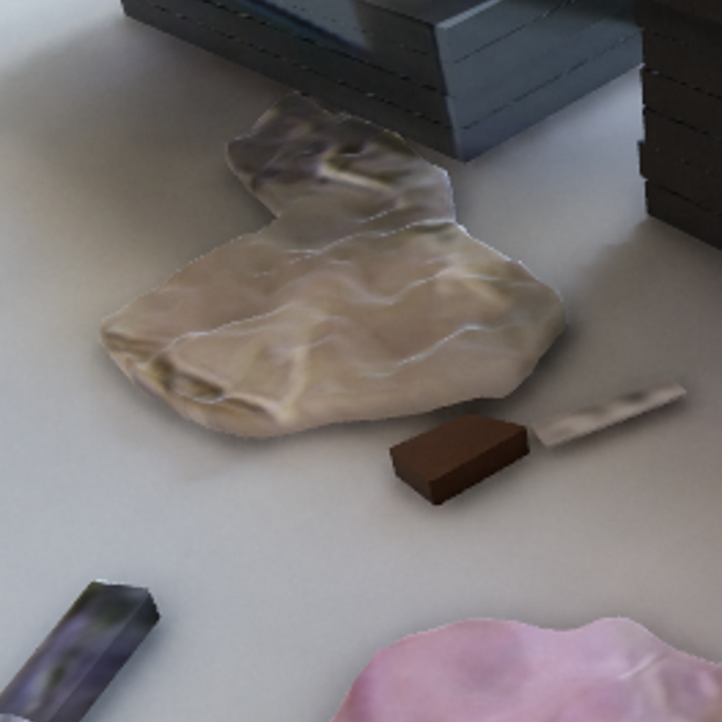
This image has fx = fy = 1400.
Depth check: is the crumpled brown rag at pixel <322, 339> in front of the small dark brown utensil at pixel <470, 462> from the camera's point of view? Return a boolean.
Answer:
False
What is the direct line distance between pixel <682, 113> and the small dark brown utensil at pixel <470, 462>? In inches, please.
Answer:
Roughly 7.4 in.
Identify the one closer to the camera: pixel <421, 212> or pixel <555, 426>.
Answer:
The nearer one is pixel <555, 426>.
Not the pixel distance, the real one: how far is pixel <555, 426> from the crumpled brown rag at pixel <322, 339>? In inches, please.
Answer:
About 4.4 in.
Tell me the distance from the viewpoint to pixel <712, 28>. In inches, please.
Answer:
Estimated at 21.9 in.
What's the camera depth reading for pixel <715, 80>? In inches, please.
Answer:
It's about 22.3 in away.
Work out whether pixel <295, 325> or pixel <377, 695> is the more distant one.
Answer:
Pixel <295, 325> is farther.
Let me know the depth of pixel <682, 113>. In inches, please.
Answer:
23.3 in, roughly.
